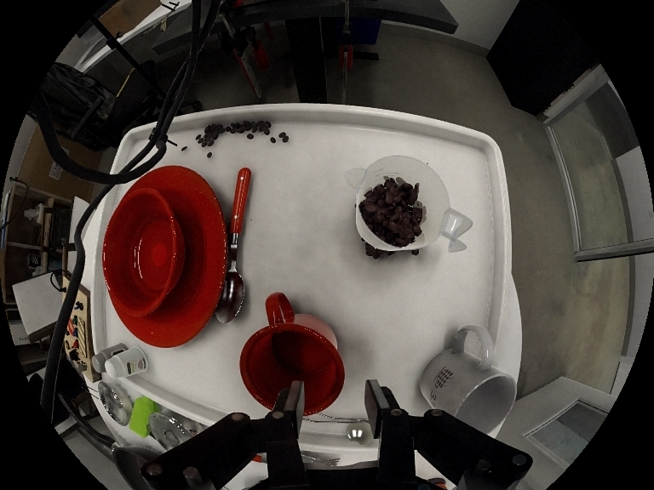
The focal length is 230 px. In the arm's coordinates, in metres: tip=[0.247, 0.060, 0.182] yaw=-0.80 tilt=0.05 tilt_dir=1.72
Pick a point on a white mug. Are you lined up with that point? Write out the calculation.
White mug: pixel (453, 376)
Spot straight below the gripper: (335, 342)
Gap right in the picture ≈ 0.120 m
Gap up in the picture ≈ -0.030 m
Picture right, in the arm's axes = (cos(yaw), sin(yaw)) = (cos(-0.80), sin(-0.80)) = (0.697, -0.717)
Picture up, in the arm's axes = (-sin(yaw), cos(yaw)) = (0.717, 0.697)
Move = gap right × picture right + gap up × picture up = 0.120 × (0.697, -0.717) + (-0.030) × (0.717, 0.697) = (0.062, -0.107) m
Goal = tip + move = (0.247, 0.060) + (0.062, -0.107) = (0.309, -0.047) m
Length of the move = √(0.062² + (-0.107)²) = 0.124 m
Lined up (within 0.02 m)? 0.124 ≥ 0.02, so no
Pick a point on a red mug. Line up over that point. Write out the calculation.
Red mug: pixel (306, 355)
Spot straight below the gripper: (335, 342)
Gap right in the picture ≈ -0.032 m
Gap up in the picture ≈ -0.017 m
Picture right, in the arm's axes = (cos(yaw), sin(yaw)) = (cos(-0.80), sin(-0.80)) = (0.697, -0.717)
Picture up, in the arm's axes = (-sin(yaw), cos(yaw)) = (0.717, 0.697)
Move = gap right × picture right + gap up × picture up = -0.032 × (0.697, -0.717) + (-0.017) × (0.717, 0.697) = (-0.034, 0.011) m
Goal = tip + move = (0.247, 0.060) + (-0.034, 0.011) = (0.213, 0.071) m
Length of the move = √((-0.034)² + 0.011²) = 0.036 m
Lined up to begin with (within 0.02 m)? 0.036 ≥ 0.02, so no
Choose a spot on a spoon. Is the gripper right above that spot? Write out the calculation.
Spoon: pixel (233, 291)
Spot straight below the gripper: (335, 342)
Gap right in the picture ≈ -0.121 m
Gap up in the picture ≈ 0.056 m
Picture right, in the arm's axes = (cos(yaw), sin(yaw)) = (cos(-0.80), sin(-0.80)) = (0.697, -0.717)
Picture up, in the arm's axes = (-sin(yaw), cos(yaw)) = (0.717, 0.697)
Move = gap right × picture right + gap up × picture up = -0.121 × (0.697, -0.717) + 0.056 × (0.717, 0.697) = (-0.044, 0.126) m
Goal = tip + move = (0.247, 0.060) + (-0.044, 0.126) = (0.203, 0.186) m
Length of the move = √((-0.044)² + 0.126²) = 0.133 m
Lined up (within 0.02 m)? 0.133 ≥ 0.02, so no
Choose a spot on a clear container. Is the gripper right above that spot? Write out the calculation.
Clear container: pixel (429, 193)
Spot straight below the gripper: (335, 342)
Gap right in the picture ≈ 0.093 m
Gap up in the picture ≈ 0.155 m
Picture right, in the arm's axes = (cos(yaw), sin(yaw)) = (cos(-0.80), sin(-0.80)) = (0.697, -0.717)
Picture up, in the arm's axes = (-sin(yaw), cos(yaw)) = (0.717, 0.697)
Move = gap right × picture right + gap up × picture up = 0.093 × (0.697, -0.717) + 0.155 × (0.717, 0.697) = (0.176, 0.041) m
Goal = tip + move = (0.247, 0.060) + (0.176, 0.041) = (0.423, 0.101) m
Length of the move = √(0.176² + 0.041²) = 0.181 m
Lined up (within 0.02 m)? 0.181 ≥ 0.02, so no
